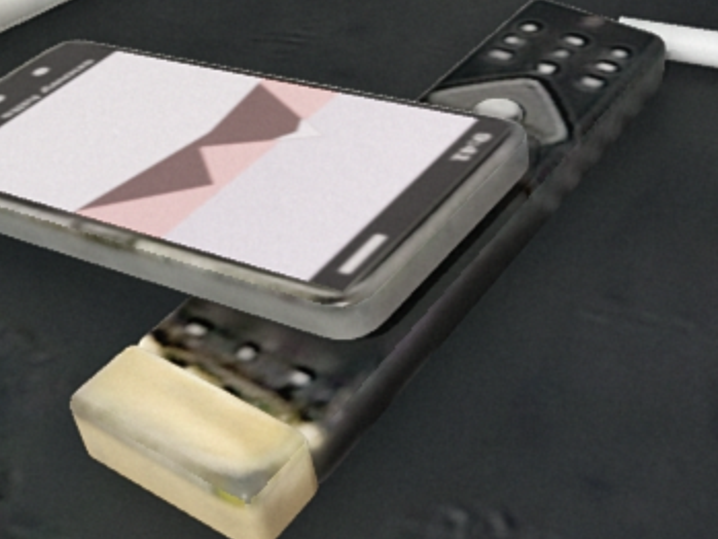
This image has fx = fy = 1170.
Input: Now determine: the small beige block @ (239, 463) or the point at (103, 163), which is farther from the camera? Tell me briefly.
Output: Probably the point at (103, 163).
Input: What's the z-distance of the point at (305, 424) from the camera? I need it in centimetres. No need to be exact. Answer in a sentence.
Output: The point at (305, 424) sits about 22 centimeters away.
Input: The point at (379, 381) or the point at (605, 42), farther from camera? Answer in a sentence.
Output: It's the point at (605, 42).
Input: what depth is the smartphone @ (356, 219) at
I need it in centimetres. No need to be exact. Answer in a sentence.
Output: I'd say 24 centimeters.
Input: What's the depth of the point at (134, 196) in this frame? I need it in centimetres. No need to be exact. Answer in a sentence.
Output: The camera is 27 centimeters from the point at (134, 196).
